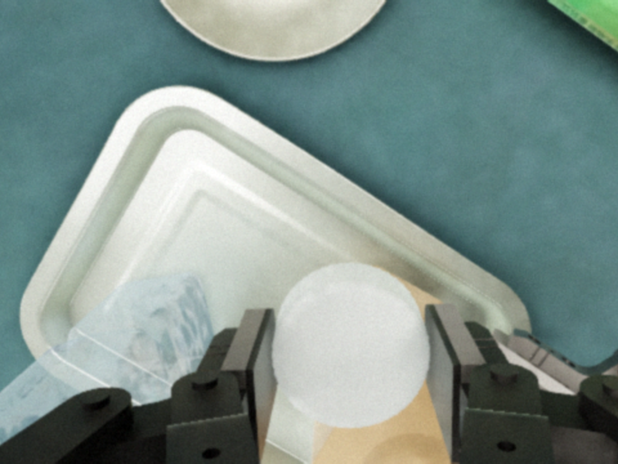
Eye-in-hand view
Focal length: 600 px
Is pixel (x=497, y=160) more remote from the camera than pixel (x=601, y=25)? yes
distance camera pixel (x=317, y=304)
Answer in a sentence. From the viewpoint of this photo, pixel (x=317, y=304) is 0.14 m away.
What's the range from the camera to pixel (x=160, y=268)? Answer in a sentence. Pixel (x=160, y=268) has a depth from the camera of 0.34 m.
